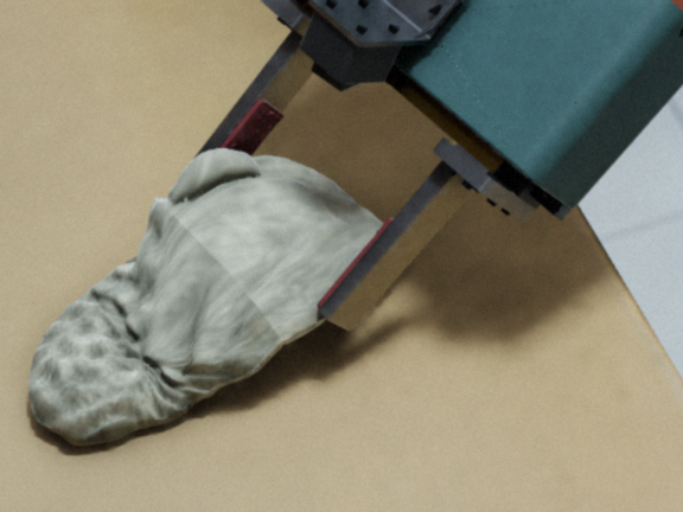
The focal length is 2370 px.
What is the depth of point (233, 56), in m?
0.957
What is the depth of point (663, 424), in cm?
80.7
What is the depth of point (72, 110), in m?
0.946
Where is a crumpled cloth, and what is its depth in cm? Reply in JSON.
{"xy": [136, 368], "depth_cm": 82.2}
